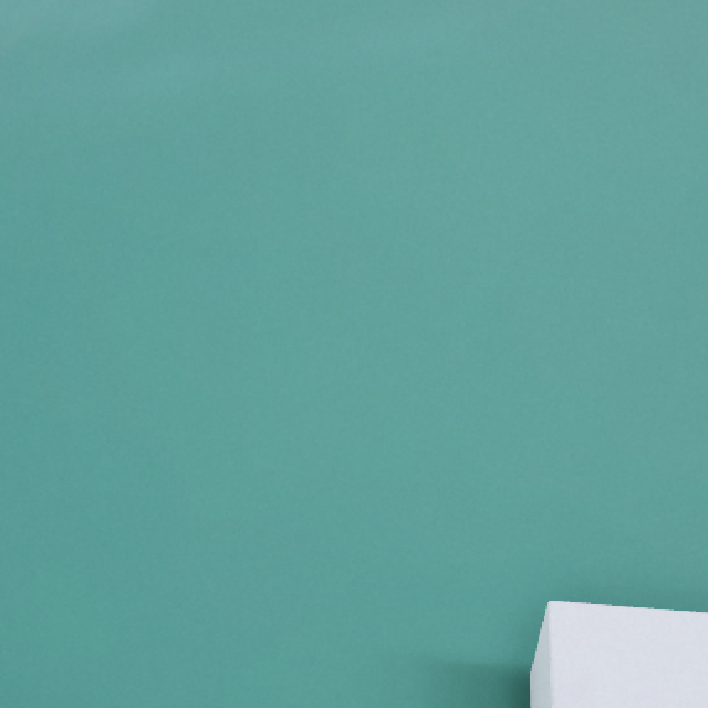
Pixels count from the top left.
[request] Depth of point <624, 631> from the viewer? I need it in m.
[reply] The camera is 0.183m from point <624, 631>.
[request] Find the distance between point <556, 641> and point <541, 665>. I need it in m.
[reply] Looks like 0.012m.
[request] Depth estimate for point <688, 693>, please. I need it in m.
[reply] It's roughly 0.176m from the lens.
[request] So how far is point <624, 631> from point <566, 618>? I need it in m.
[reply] approx 0.010m
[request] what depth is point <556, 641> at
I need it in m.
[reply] It's roughly 0.182m from the lens.
